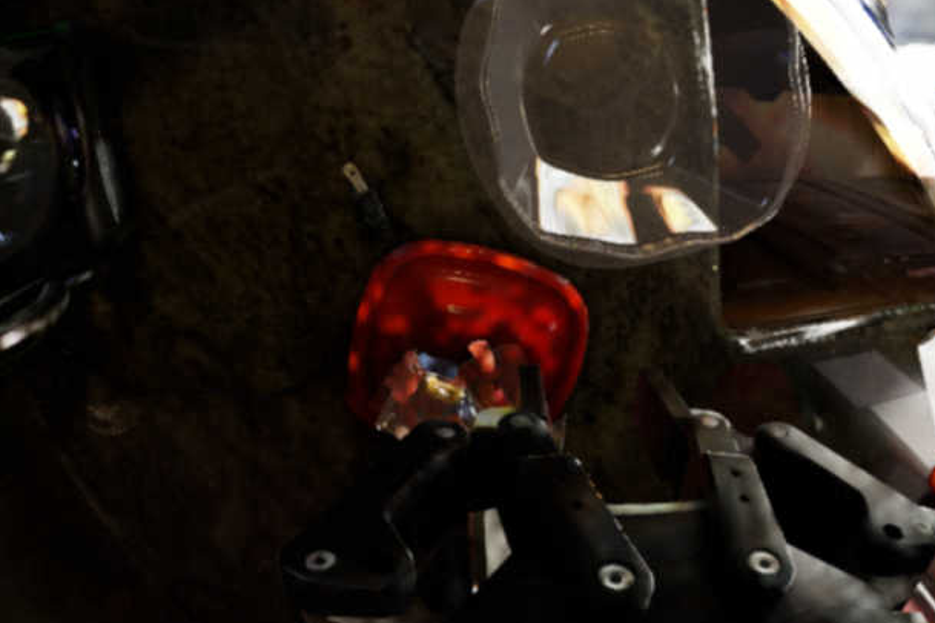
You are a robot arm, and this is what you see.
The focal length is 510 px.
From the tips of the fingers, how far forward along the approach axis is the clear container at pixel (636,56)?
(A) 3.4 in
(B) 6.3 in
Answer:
B
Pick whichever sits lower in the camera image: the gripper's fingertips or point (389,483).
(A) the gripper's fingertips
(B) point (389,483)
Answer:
B
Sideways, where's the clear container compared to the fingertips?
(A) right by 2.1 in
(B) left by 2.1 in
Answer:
A
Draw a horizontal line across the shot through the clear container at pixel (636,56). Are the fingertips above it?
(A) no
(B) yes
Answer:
A
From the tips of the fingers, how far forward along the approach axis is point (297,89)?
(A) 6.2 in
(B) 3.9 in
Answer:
A
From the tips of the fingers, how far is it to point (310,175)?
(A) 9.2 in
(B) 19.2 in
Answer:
A
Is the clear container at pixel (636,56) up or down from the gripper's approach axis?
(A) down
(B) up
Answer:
B
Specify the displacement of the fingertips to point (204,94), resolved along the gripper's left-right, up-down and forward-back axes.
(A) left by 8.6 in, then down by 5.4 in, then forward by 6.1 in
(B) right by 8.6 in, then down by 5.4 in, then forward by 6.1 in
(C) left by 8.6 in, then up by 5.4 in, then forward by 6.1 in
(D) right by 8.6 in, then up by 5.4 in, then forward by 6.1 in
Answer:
C
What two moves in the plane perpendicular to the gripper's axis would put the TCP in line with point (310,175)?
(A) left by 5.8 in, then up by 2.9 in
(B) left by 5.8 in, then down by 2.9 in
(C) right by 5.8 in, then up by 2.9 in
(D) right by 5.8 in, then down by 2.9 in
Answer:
A
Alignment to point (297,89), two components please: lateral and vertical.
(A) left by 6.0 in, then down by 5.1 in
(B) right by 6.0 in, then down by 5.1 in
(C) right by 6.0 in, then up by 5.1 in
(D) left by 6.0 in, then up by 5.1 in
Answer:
D
